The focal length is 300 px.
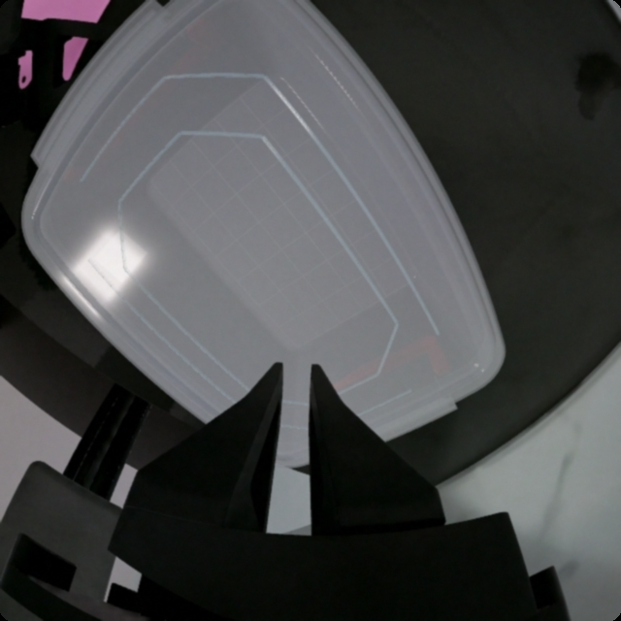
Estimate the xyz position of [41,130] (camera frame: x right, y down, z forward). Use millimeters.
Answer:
(-210, -140, 134)

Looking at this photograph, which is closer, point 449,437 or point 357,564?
point 357,564

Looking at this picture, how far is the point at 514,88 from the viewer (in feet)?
0.408

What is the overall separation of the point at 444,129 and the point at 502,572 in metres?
0.200

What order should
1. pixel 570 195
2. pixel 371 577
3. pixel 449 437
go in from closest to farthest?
1. pixel 371 577
2. pixel 570 195
3. pixel 449 437

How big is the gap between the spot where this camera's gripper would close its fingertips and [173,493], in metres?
0.080

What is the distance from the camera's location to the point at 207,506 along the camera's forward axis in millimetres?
39

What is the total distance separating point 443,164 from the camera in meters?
0.158

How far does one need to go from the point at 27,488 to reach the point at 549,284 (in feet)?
2.096

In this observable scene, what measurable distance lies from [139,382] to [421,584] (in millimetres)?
302

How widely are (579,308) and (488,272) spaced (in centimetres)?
13.3

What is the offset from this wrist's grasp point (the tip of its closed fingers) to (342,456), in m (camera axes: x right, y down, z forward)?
(0.012, 0.004, -0.063)

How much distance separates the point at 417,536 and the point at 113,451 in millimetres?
629

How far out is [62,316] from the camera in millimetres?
223

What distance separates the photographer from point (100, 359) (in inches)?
9.79

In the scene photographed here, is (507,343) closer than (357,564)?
No

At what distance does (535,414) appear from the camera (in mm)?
289

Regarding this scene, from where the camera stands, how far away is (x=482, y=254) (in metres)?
0.188

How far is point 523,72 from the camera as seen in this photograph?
0.116 meters

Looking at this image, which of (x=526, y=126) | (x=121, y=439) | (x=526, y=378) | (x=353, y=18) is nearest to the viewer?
(x=353, y=18)

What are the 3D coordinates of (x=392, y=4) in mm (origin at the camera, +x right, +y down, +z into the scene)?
(48, -180, 105)

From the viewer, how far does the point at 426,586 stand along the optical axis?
0.029m

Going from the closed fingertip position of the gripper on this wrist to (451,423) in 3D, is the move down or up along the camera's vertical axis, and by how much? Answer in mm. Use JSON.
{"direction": "down", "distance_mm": 98}

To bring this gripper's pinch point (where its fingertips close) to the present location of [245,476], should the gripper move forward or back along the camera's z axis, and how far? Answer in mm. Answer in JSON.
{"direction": "back", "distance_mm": 65}

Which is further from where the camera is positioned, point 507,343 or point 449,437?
point 449,437

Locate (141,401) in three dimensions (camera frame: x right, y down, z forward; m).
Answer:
(-0.382, 0.204, 0.579)

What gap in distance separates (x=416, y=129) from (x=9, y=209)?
1.122 ft
